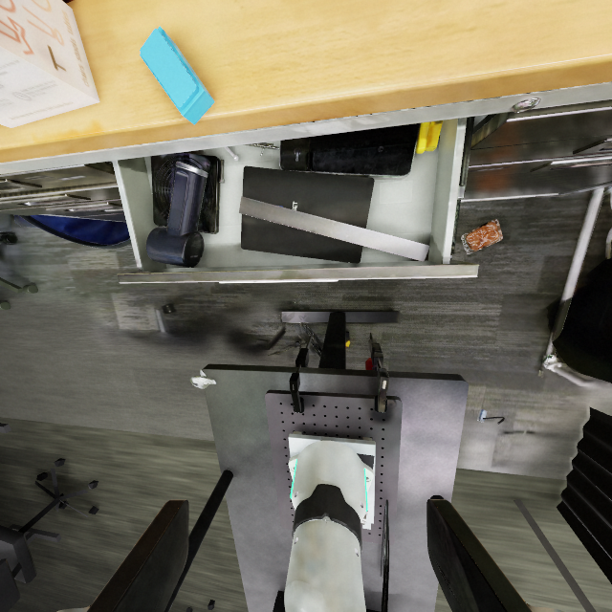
Query: Along the tool's pointing axis, how far past the tip is the black flat case at (297,185)? [cm] Tell me briefly.
Result: Roughly 25.5 cm.
Query: Can you tell how far the metal strip at (279,211) is from the camera? [cm] Tell me briefly.
Result: Depth: 36.0 cm.
Query: Approach-axis distance from fingertips to point (221,231), please. [cm] Tell me briefly.
Result: Approximately 33.1 cm.
Query: Teleop check — nudging the hand 16 cm forward, would it still be short of the blue block at (183,91)?
Result: no
Query: How far to the left or right of where the gripper is pointing is the metal strip at (279,211)? [cm] Tell me briefly.
Result: Just about 4.2 cm to the left.
